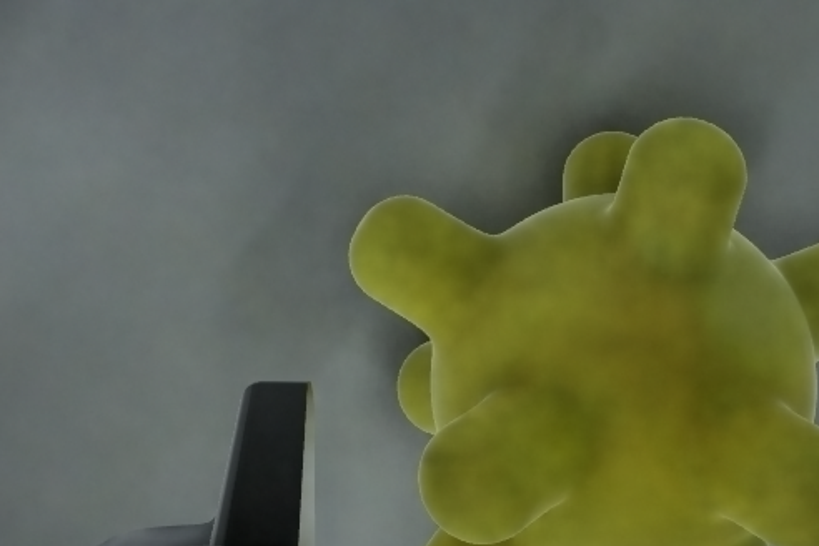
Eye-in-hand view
Q1. What's the left/right, up/down, in/out move that gets the jaws onto the point at (x=110, y=252)? I need it in millimeters.
A1. Left 69 mm, up 2 mm, forward 54 mm

Q2. Give me the side offset to the point at (x=80, y=358), measured from the fingertips. I need it in millimeters.
A2. Left 74 mm

Q3. What's the approach distance from the fingertips to the point at (x=80, y=358)? I need it in millimeters.
A3. About 52 mm

